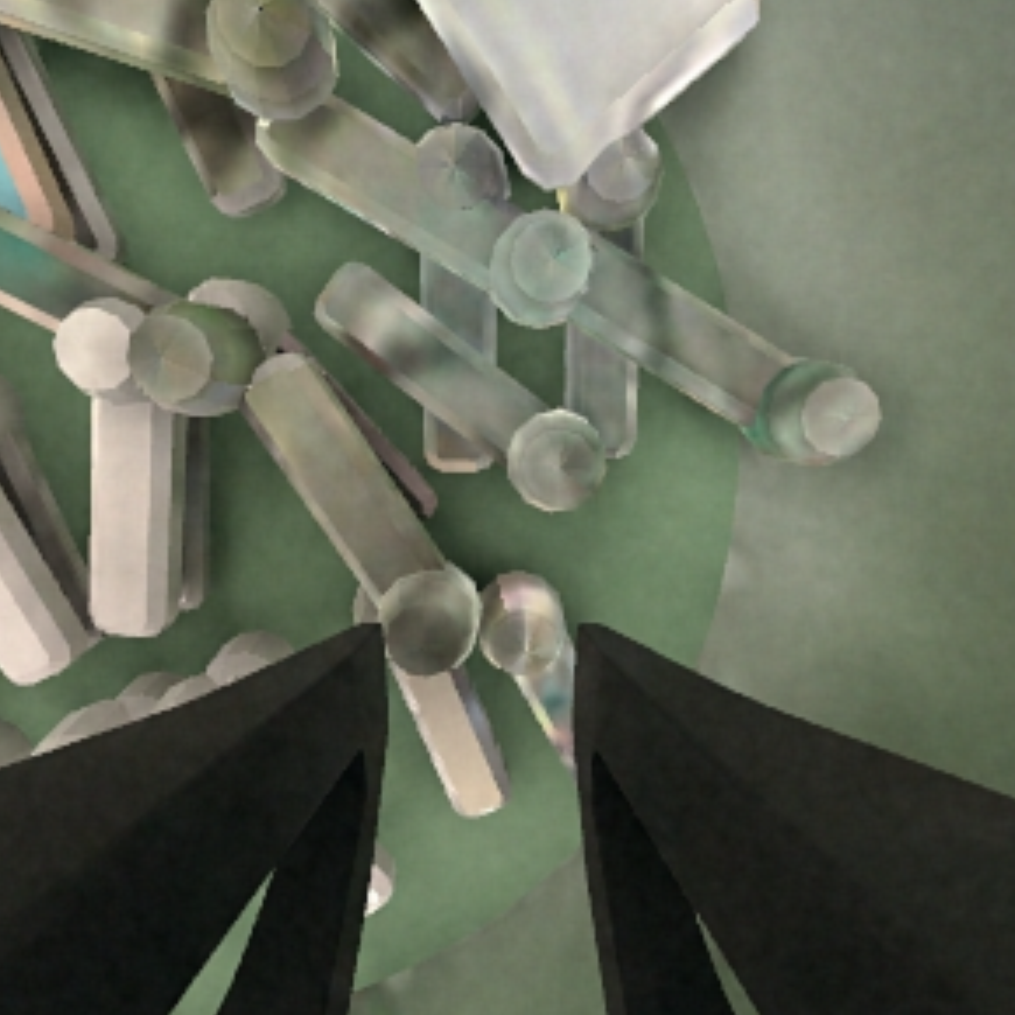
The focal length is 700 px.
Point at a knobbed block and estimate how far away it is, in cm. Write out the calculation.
Position in the image: (278, 400)
Endpoints: (273, 357), (456, 664)
Apparent size = sqrt((456 - 273)^2 + (664 - 357)^2) = 357 px
True size: about 4.6 cm
Distance = focal length * true size / apparent size = 700 * 4.6 / 357 = 9.0 cm
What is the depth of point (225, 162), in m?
0.100
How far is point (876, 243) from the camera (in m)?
0.091
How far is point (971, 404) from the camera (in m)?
0.087
